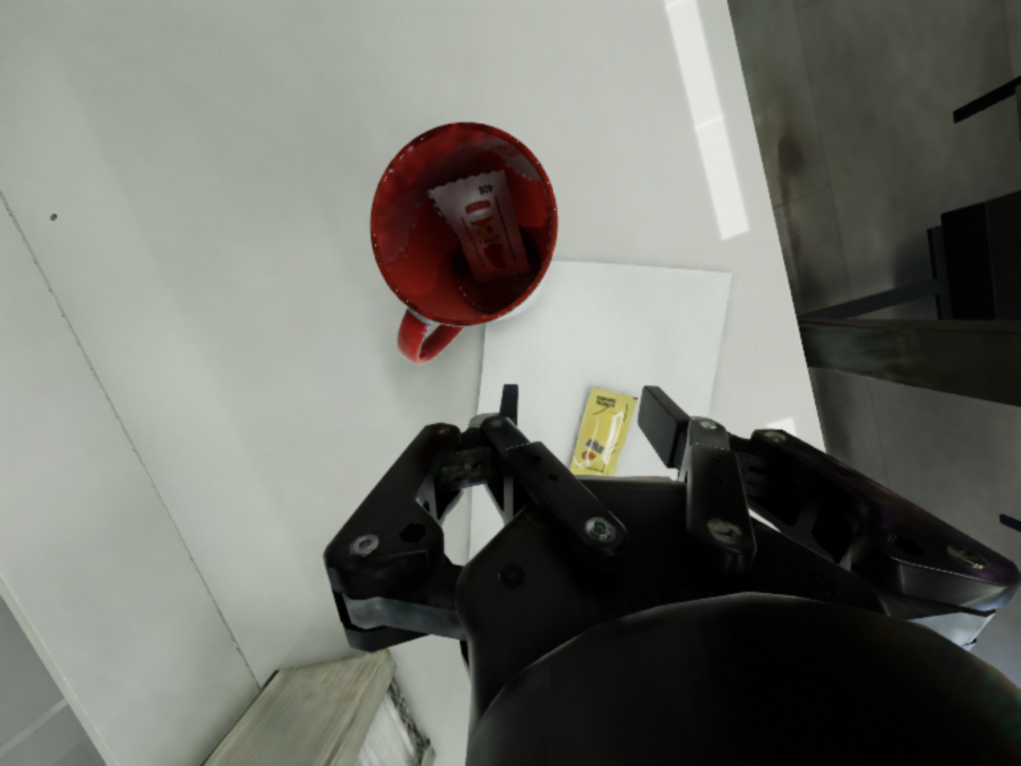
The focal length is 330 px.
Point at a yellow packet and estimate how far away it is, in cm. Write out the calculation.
Pixel: (605, 418)
Edges: (579, 428), (624, 441)
Size in pixels = √((624 − 579)² + (441 − 428)²) = 47 px
Real size ≈ 3.8 cm
Distance = focal length × real size / size in pixels = 330 × 3.8 / 47 = 26.7 cm
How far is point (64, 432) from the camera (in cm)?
28.8
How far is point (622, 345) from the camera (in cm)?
26.2
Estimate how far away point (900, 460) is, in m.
1.068
